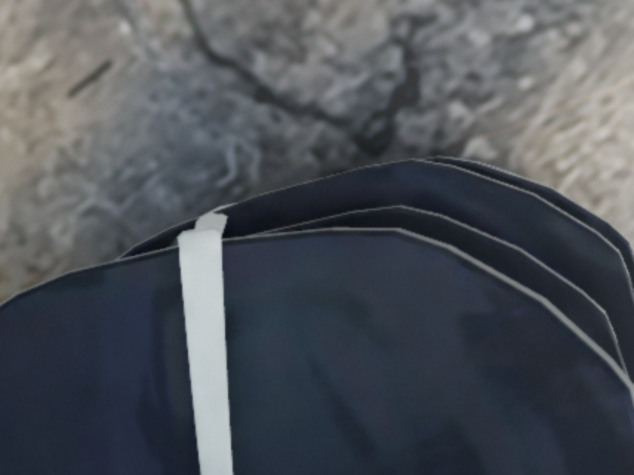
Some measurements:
In terms of distance to the camera, which is greater: the surface at (x=200, y=40) or the surface at (x=215, y=304)?
[A] the surface at (x=200, y=40)
[B] the surface at (x=215, y=304)
-> A
What's the distance between the surface at (x=519, y=172) and the surface at (x=200, y=40)?
[A] 64mm
[B] 30mm
-> A
Is the surface at (x=85, y=292) nearer to the camera than the surface at (x=519, y=172), or the other way round?
[A] the surface at (x=85, y=292)
[B] the surface at (x=519, y=172)
-> A
Can you tell how far the surface at (x=440, y=258) is from the camera?
[A] 46mm
[B] 80mm
-> B
